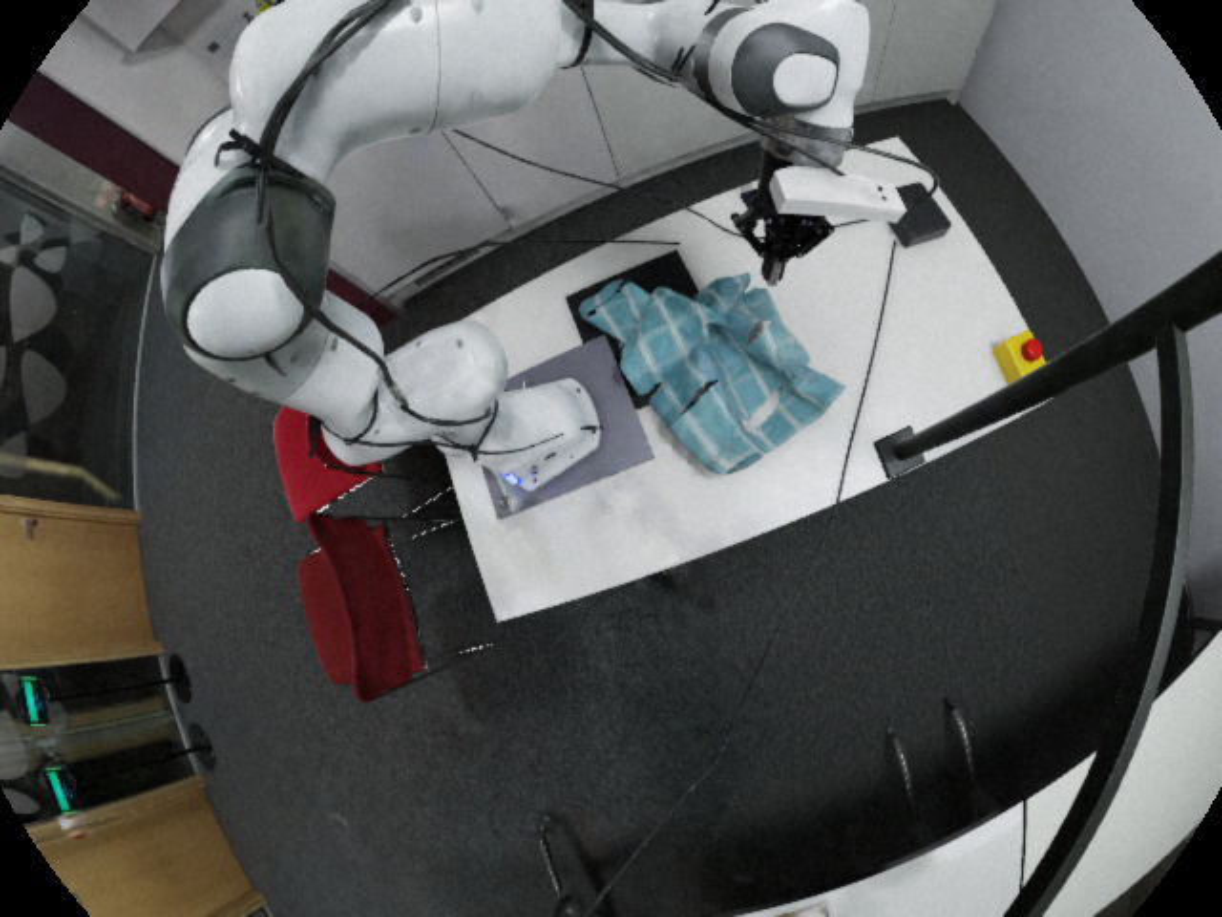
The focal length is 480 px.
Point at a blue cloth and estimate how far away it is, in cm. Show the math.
Location: (671, 350)
Opposite edges: (658, 287), (783, 442)
Span in the image = √((783 − 658)² + (442 − 287)²) = 199 px
True span ≈ 32.7 cm
Distance from the camera = focal length × true span / span in the image = 480 × 32.7 / 199 = 78.9 cm
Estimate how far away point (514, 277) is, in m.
1.79
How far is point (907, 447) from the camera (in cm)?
65.0
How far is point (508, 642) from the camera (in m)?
1.59
